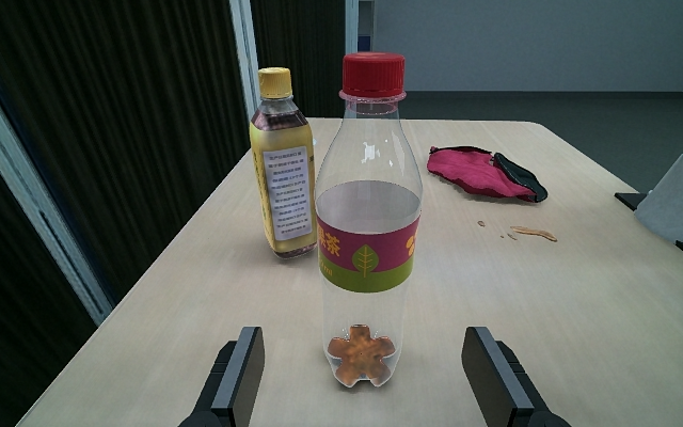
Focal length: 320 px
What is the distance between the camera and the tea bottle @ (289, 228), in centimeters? 35.6 centimeters.
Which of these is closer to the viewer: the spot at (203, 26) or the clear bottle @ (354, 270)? The clear bottle @ (354, 270).
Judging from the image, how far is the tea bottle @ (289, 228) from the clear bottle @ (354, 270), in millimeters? 188 millimeters.
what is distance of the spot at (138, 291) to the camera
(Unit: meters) 0.341 meters.
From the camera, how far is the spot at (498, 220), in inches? 17.8 inches.
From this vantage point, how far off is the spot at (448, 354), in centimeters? 27.8 centimeters.
